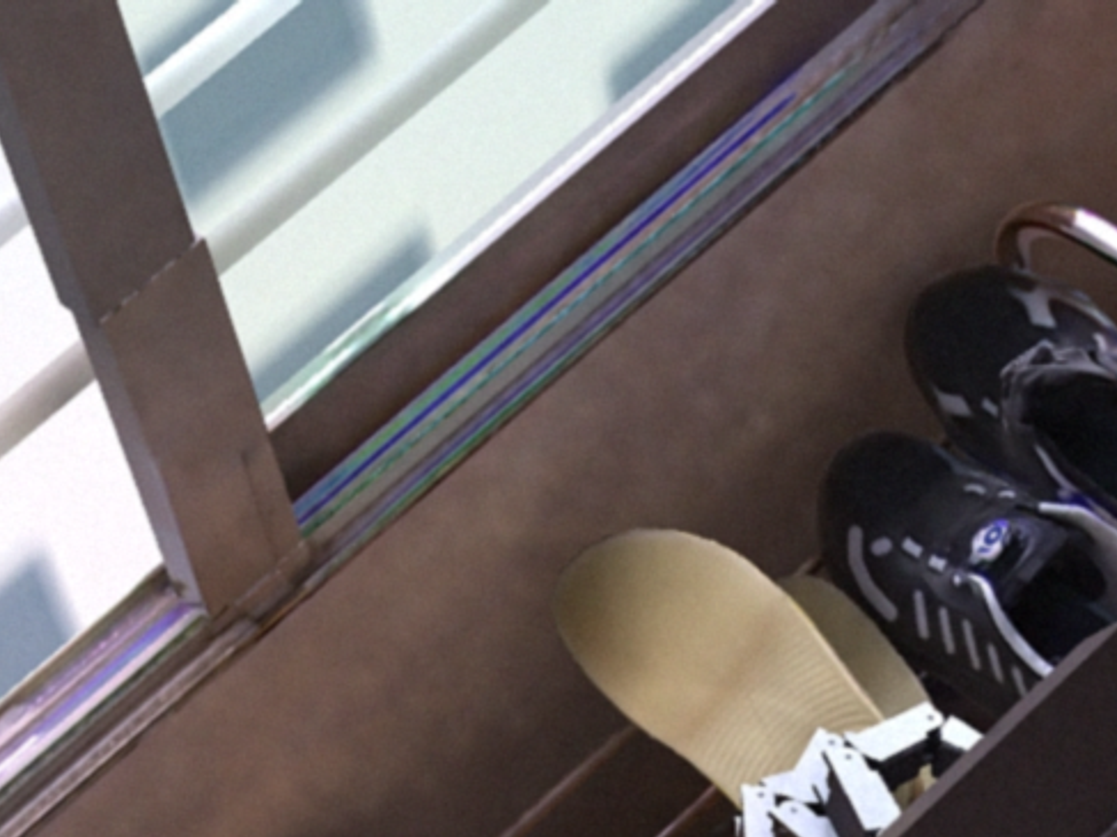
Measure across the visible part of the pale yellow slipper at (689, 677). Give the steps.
Real size ≈ 9.6 cm
Endpoints: (640, 727), (779, 588)
Size in the image = sqrt((779 - 640)^2 + (727 - 588)^2) = 197 px
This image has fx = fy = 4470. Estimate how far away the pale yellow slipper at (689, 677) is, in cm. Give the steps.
Depth = focal length * real size / size in the image = 4470 * 9.6 / 197 = 217.8 cm
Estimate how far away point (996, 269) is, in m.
2.354
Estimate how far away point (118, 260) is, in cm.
192.5
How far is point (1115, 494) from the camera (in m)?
2.313
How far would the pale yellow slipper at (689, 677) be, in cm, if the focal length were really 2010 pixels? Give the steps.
Depth = focal length * real size / size in the image = 2010 * 9.6 / 197 = 97.9 cm
